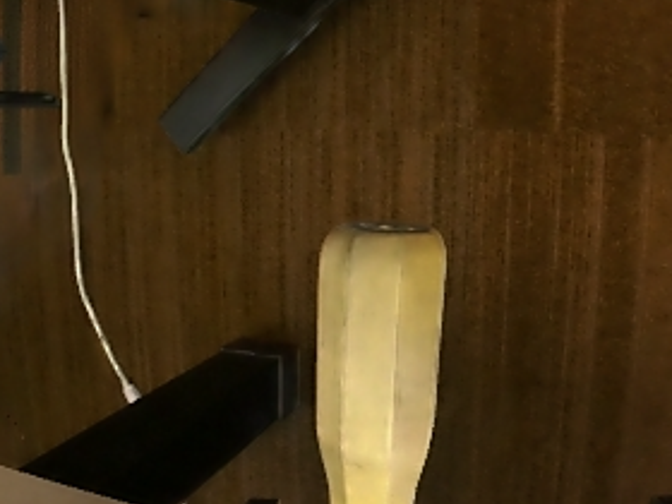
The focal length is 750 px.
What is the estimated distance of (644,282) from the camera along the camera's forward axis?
959mm

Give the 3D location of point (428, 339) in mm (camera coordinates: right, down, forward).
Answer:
(26, 25, 209)

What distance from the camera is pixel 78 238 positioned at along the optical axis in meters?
1.271

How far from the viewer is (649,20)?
0.906 meters

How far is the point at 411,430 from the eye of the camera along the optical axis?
211 millimetres

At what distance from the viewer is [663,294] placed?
0.951m

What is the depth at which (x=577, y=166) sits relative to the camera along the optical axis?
97.0 centimetres

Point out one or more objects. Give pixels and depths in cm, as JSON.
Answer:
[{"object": "foosball stick", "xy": [363, 430], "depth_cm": 20.9}]

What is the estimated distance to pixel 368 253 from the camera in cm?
20.2

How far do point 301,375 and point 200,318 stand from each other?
0.638 feet

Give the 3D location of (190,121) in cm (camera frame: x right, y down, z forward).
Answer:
(-21.0, -19.0, 106.9)

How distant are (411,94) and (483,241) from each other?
228 millimetres

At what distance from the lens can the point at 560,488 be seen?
104.1 cm
